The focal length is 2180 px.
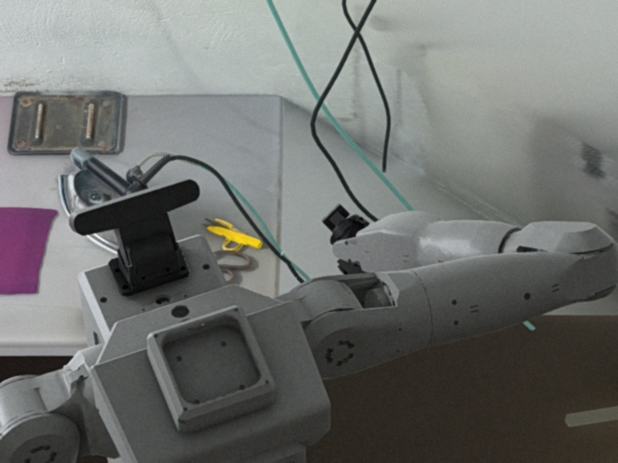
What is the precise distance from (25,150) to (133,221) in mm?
1376

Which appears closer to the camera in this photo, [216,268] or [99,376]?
[99,376]

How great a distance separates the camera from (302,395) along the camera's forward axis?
2749 mm

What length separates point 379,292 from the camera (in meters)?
3.052

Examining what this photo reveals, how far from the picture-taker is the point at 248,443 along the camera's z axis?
2.739m

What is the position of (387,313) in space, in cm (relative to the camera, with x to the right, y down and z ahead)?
(10.8, 11.3, 300.8)

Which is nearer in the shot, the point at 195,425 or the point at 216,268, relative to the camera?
the point at 195,425

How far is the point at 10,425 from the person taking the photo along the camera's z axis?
288.2 centimetres

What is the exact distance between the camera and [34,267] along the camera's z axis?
159.34 inches

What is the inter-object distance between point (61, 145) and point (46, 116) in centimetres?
8.4

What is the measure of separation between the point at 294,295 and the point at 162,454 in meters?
0.405

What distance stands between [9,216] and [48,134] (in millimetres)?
212

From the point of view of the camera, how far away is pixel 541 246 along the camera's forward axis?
3204mm

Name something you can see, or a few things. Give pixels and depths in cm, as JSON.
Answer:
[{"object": "black iron power cord", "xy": [144, 181], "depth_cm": 397.6}, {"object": "steam hose", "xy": [298, 268], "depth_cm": 410.5}, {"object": "scissors", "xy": [231, 272], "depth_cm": 402.4}, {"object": "iron rest plate", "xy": [95, 124], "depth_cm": 426.5}, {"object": "yellow thread snips", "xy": [226, 232], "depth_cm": 408.2}]

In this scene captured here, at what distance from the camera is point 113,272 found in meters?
2.945

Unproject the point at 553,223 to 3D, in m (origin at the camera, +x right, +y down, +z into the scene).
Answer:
(0.363, -0.013, 3.246)

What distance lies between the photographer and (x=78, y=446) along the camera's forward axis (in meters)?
2.946

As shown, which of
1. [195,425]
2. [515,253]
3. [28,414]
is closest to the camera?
[195,425]
